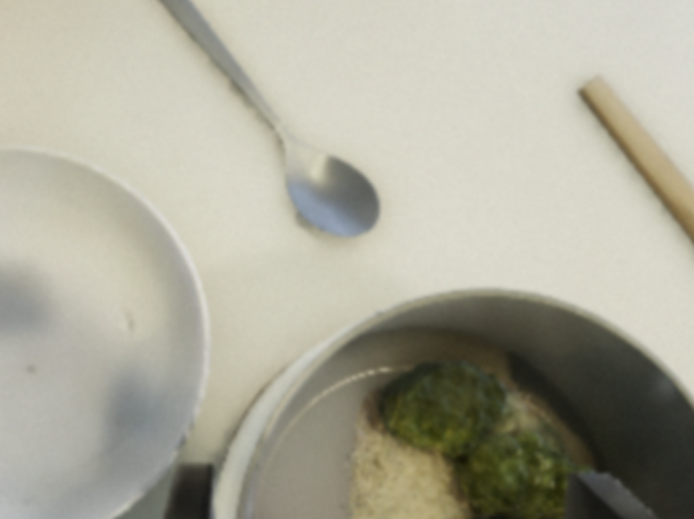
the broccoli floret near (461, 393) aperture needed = 5.5 cm.
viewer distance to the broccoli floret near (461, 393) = 39.0 cm.
